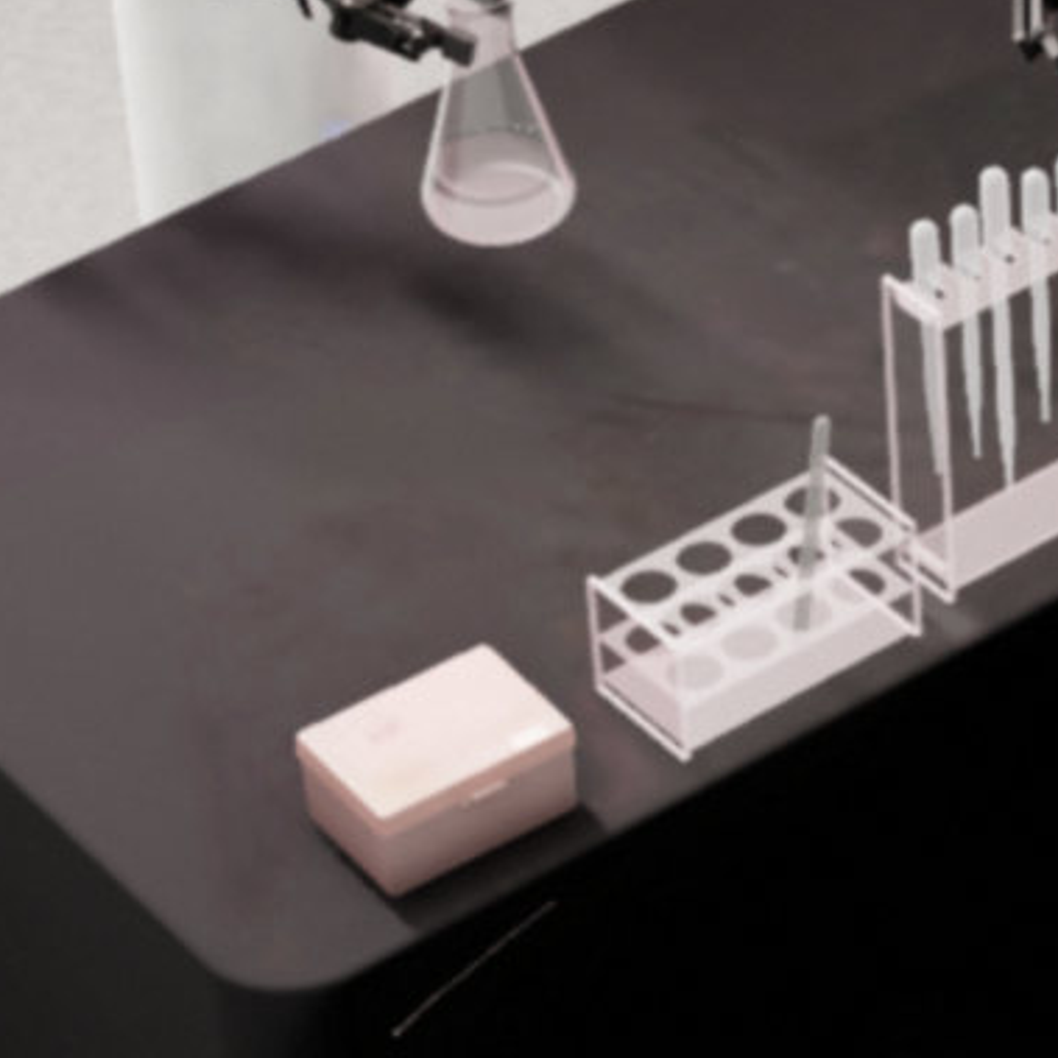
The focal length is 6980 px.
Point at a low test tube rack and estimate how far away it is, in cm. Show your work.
Position in the image: (660, 679)
Endpoints: (597, 689), (915, 526)
Size in pixels = √((915 - 597)² + (689 - 526)²) = 357 px
Real size ≈ 18.5 cm
Depth = focal length × real size / size in pixels = 6980 × 18.5 / 357 = 361.7 cm
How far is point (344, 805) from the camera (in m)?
3.507
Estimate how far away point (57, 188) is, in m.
5.264
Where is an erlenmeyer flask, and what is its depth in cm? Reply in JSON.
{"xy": [489, 129], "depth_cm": 381.0}
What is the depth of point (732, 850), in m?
3.598
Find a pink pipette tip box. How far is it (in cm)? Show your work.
Position in the image: (392, 788)
Endpoints: (321, 826), (558, 711)
Size in pixels = √((558 - 321)² + (826 - 711)²) = 263 px
Real size ≈ 13.5 cm
Depth = focal length × real size / size in pixels = 6980 × 13.5 / 263 = 358.3 cm
